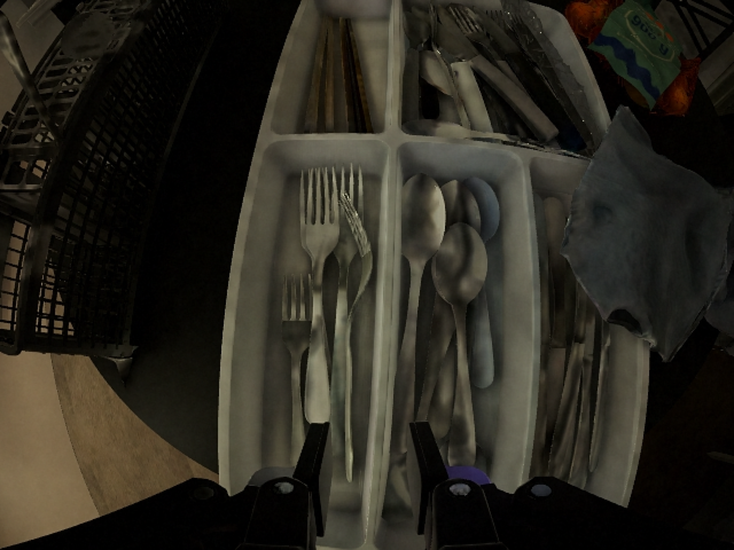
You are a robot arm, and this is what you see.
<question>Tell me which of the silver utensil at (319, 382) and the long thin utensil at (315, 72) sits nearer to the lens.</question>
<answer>The silver utensil, it seems.</answer>
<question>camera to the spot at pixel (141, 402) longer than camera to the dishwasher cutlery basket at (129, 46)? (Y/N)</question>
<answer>Y</answer>
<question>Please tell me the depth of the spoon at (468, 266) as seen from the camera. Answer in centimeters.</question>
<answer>The camera is 20.2 cm from the spoon at (468, 266).</answer>
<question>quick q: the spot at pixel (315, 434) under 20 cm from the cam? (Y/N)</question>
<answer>Y</answer>
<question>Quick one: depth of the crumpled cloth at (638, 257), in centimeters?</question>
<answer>It's roughly 16.0 cm from the lens.</answer>
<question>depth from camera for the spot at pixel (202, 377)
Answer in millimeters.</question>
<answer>The spot at pixel (202, 377) sits about 223 mm away.</answer>
